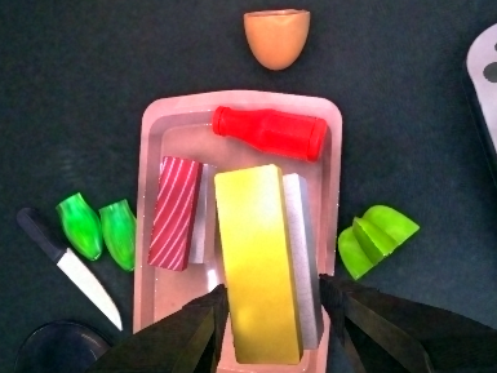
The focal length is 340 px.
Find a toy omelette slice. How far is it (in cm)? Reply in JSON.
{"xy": [270, 340], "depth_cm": 12.7}
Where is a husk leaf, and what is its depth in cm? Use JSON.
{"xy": [72, 221], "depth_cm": 27.4}
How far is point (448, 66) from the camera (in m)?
0.222
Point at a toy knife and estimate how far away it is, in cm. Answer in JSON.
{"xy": [43, 234], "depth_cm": 27.8}
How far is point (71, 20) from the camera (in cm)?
28.0
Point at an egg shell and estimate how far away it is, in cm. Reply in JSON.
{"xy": [287, 35], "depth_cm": 20.8}
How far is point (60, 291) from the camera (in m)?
0.293
